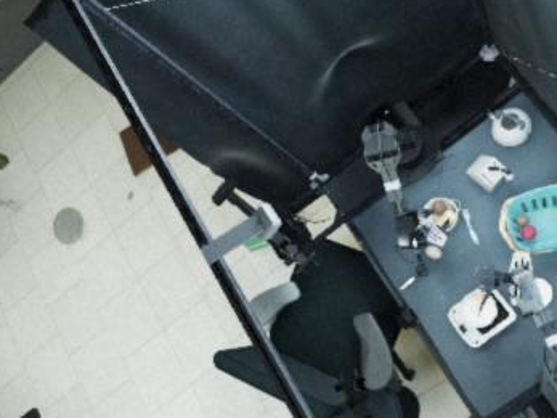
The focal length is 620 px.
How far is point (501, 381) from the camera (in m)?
1.990
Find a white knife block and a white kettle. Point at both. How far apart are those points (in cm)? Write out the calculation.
White knife block: pixel (487, 177), depth ≈ 197.4 cm
White kettle: pixel (524, 134), depth ≈ 202.5 cm
Difference across the image ≈ 20.1 cm
Depth difference = 202.5 - 197.4 = 5.1 cm
Distance = √(difference across the image² + depth difference²) = √(20.1² + 5.1²) = 20.7 cm
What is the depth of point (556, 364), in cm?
151.3
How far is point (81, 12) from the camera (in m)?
1.124
